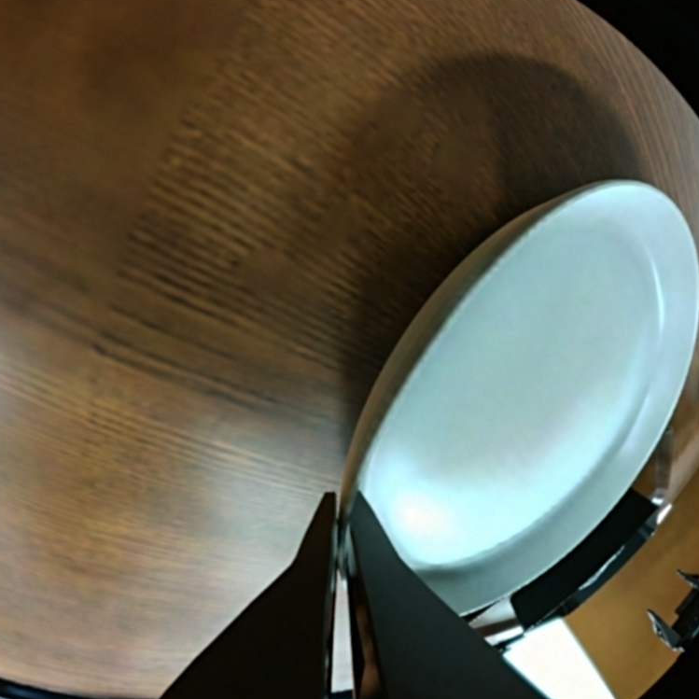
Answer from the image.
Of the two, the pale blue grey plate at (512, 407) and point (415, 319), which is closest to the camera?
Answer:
point (415, 319)
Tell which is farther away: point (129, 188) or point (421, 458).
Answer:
point (421, 458)
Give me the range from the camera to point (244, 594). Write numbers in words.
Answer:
one hundred thirty-five millimetres
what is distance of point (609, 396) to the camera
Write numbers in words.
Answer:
one hundred forty-one millimetres
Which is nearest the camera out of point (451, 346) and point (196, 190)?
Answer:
point (196, 190)
